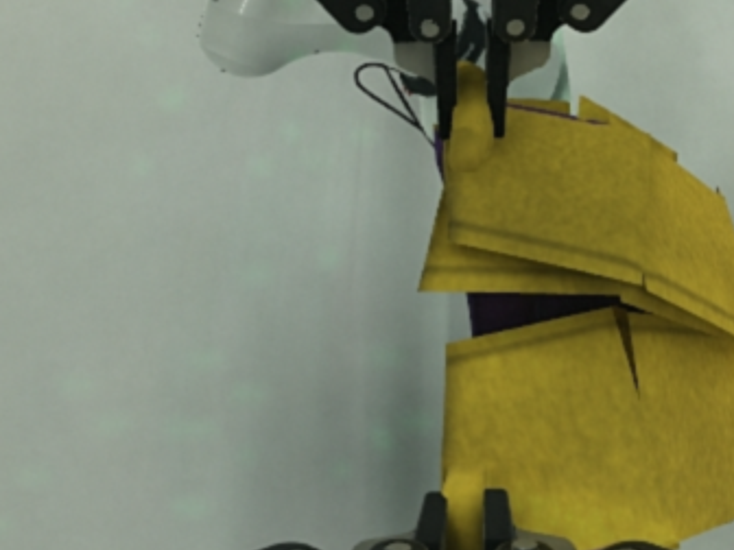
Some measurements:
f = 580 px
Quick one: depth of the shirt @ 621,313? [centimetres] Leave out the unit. 17.6
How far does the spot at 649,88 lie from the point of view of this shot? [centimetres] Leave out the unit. 38.6
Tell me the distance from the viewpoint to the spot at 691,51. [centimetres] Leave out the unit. 35.8
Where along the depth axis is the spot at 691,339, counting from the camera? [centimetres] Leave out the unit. 18.0
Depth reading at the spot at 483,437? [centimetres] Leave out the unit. 15.3
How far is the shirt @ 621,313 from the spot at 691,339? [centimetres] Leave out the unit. 3.2
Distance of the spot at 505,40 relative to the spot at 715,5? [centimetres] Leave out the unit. 31.5
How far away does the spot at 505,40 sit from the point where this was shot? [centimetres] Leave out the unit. 15.7
